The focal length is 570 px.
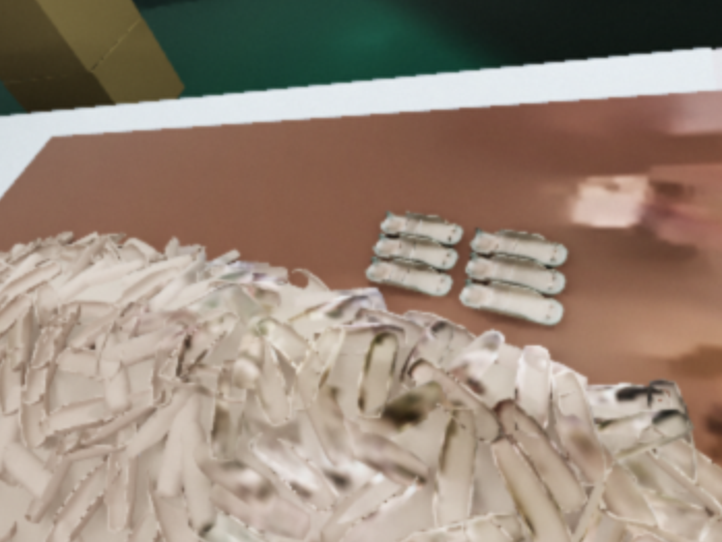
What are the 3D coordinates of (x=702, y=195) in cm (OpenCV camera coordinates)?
(32.7, -7.9, 57.2)

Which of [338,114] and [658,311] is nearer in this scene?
[658,311]

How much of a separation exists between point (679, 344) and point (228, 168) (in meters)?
0.602

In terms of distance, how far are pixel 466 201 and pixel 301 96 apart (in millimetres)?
386

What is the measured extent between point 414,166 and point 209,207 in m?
0.288

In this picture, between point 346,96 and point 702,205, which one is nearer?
point 702,205

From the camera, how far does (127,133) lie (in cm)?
97.6

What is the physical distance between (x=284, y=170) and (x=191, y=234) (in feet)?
0.505

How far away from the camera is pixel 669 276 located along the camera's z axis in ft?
1.746

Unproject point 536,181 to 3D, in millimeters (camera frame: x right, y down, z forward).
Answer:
(191, -106, 642)

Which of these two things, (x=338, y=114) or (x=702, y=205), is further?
(x=338, y=114)

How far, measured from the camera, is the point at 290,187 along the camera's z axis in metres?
0.758

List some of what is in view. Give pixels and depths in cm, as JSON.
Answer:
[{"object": "whitish elongated plastic shell", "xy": [514, 265], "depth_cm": 57.9}]

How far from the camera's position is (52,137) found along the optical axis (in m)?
1.051

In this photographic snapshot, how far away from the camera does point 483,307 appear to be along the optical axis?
552 mm

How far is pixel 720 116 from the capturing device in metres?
0.624

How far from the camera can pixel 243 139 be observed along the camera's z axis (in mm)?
859

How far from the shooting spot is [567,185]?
2.056ft
